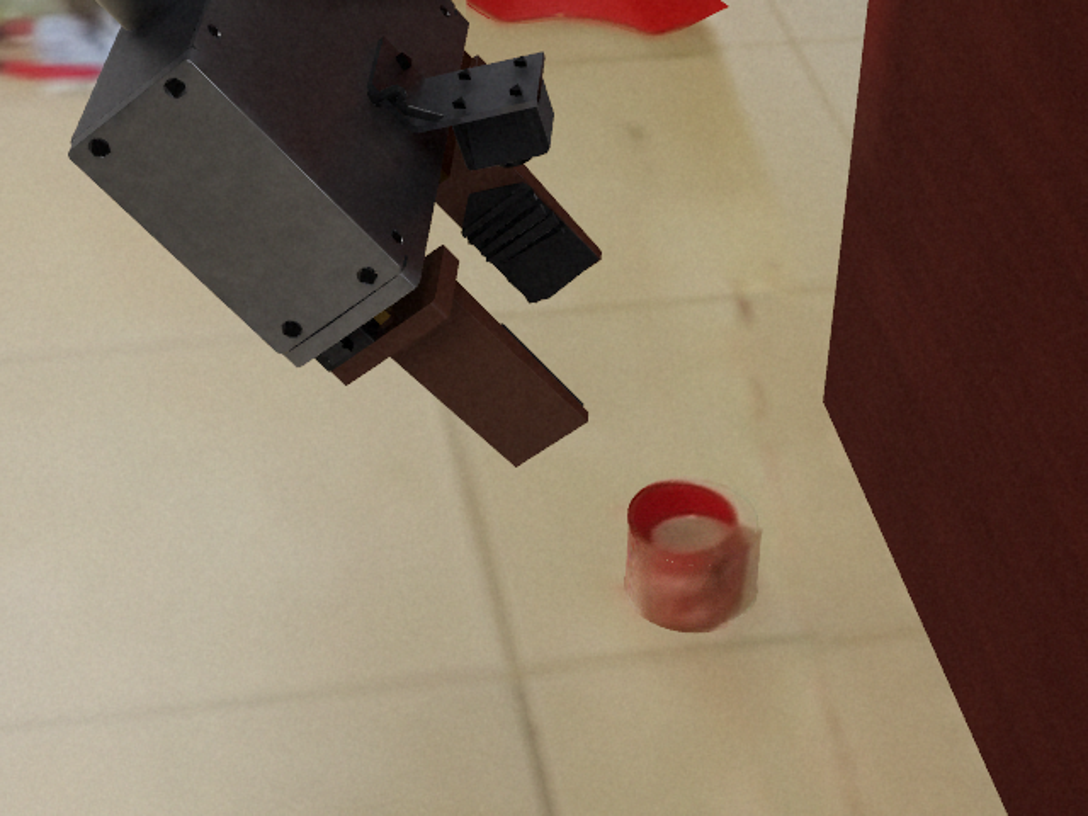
- the red cylinder seen at [716, 532] distance from lens: 1.62 metres.
- true width of the red cylinder seen at [716, 532]: 0.09 metres.
